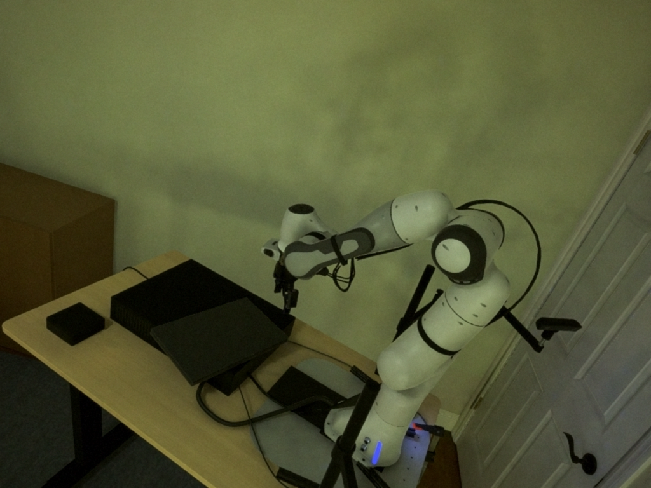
Please give distance of the surface at [369, 439] from the surface at [594, 407].
approx. 0.87m
Not the pixel distance, the real one: how far is the surface at [619, 238] from the black rectangular slab @ [215, 338]?
approx. 1.50m
I want the one farther from the camera, the surface at [467, 286] or the surface at [369, 439].
the surface at [369, 439]
How far does the camera sit from the black rectangular slab @ [215, 338]?
approx. 1.21m
Give me the range from the camera to the surface at [648, 396].
approx. 1.19m
please estimate depth for the surface at [594, 407]
approx. 1.40m
So is the surface at [630, 225] further from the camera than 3m, would you say? Yes or no?
no
